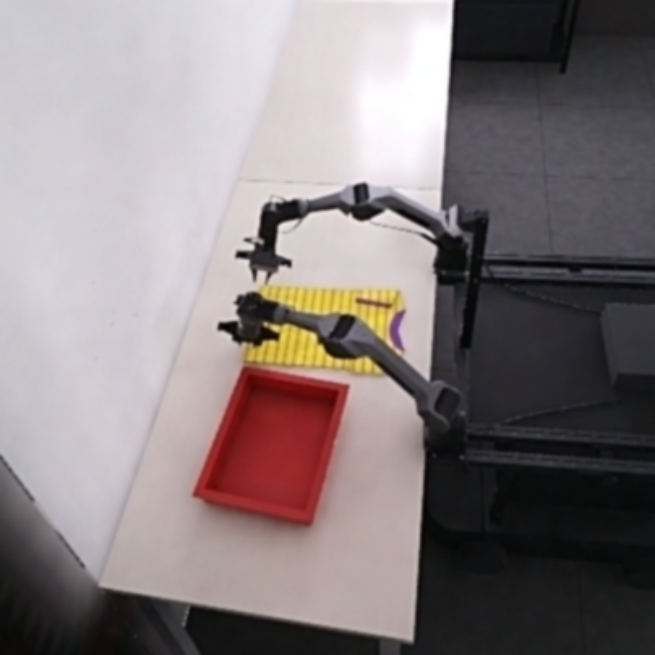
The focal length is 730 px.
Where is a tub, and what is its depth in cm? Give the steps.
Location: (253, 464)
Edge pixels: (219, 428), (330, 458)
Apparent size = √((330 - 219)² + (458 - 428)²) = 115 px
Real size ≈ 28.8 cm
Distance from the camera = focal length × real size / apparent size = 730 × 28.8 / 115 = 182.8 cm
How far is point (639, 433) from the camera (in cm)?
179.1
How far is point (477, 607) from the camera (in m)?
2.250
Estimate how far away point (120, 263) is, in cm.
163.4
